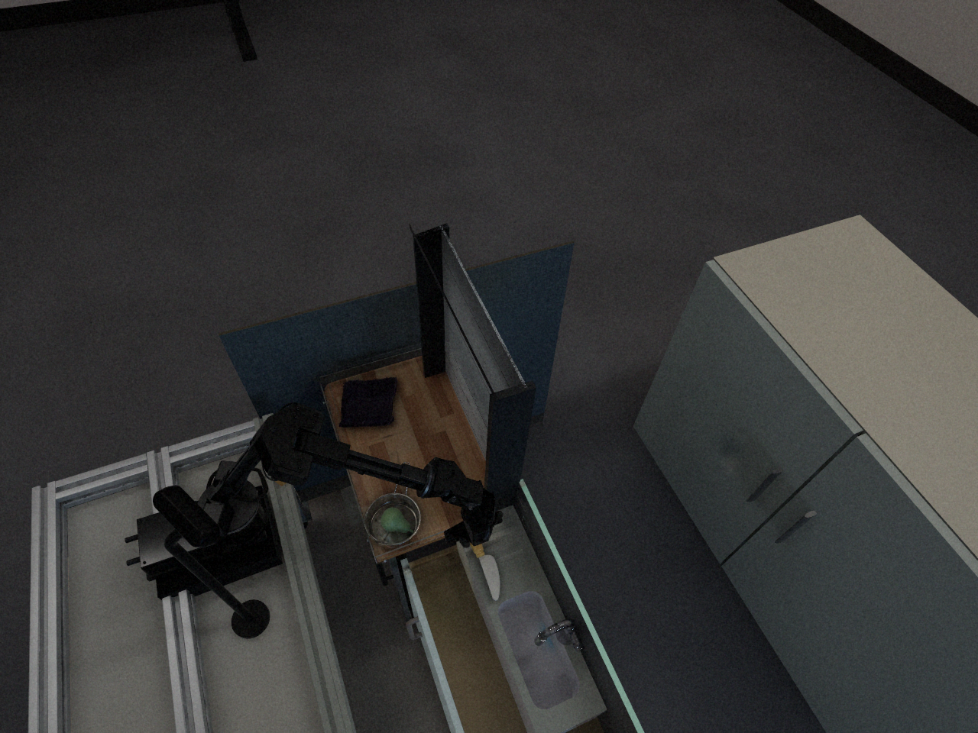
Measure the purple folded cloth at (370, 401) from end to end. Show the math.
Physical size ~ 10.2 cm
Edges: (341, 403), (392, 401)
Size in the image = sqrt((392 - 341)**2 + (403 - 401)**2) = 51 px
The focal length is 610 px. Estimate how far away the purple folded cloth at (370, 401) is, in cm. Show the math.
Depth = focal length * physical size / size in the image = 610 * 10.2 / 51 = 122.0 cm
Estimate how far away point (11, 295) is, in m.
2.03
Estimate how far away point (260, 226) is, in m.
2.28
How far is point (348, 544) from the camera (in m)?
1.57
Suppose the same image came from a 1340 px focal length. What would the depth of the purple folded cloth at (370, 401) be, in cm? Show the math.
Depth = focal length * physical size / size in the image = 1340 * 10.2 / 51 = 268.0 cm
